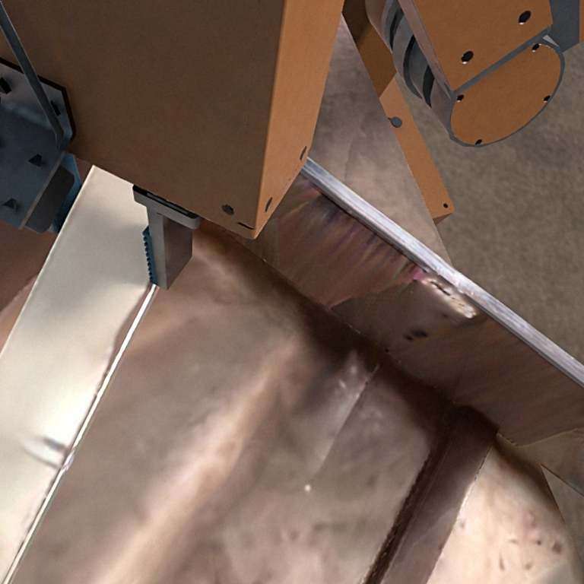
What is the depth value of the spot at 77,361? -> It's roughly 26.4 centimetres from the lens.
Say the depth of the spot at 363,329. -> The camera is 56.8 centimetres from the spot at 363,329.
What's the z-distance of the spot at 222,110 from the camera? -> 14.2 centimetres.
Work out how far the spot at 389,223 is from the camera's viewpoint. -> About 41.7 centimetres from the camera.
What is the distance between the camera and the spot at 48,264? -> The camera is 26.4 centimetres from the spot at 48,264.
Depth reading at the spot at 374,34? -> It's about 86.3 centimetres away.
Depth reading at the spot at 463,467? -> Roughly 54.5 centimetres from the viewpoint.
